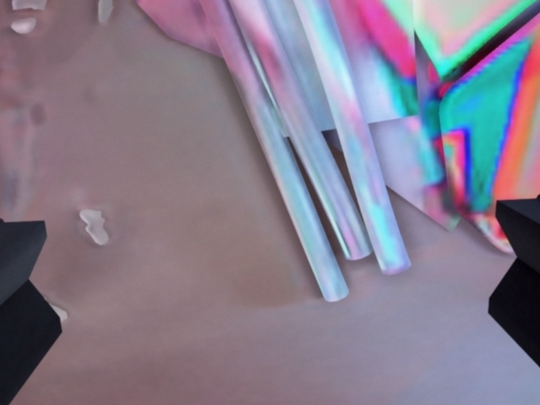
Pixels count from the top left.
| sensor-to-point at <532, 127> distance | 19cm |
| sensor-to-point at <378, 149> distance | 20cm |
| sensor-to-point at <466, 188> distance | 20cm |
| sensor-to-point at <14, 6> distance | 19cm |
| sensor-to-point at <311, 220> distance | 20cm |
